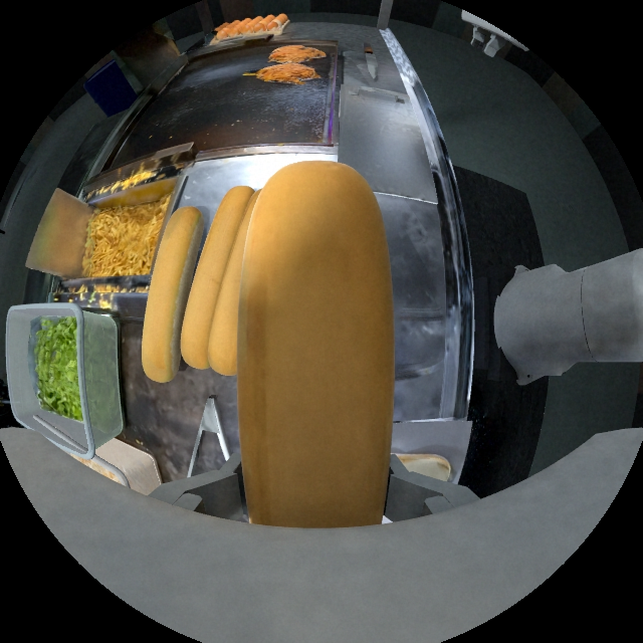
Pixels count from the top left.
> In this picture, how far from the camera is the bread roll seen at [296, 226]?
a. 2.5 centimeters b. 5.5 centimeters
b
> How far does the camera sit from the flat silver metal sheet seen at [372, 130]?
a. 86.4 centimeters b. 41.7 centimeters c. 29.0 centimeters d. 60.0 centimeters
c
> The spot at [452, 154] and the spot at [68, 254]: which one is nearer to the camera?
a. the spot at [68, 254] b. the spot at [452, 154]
a
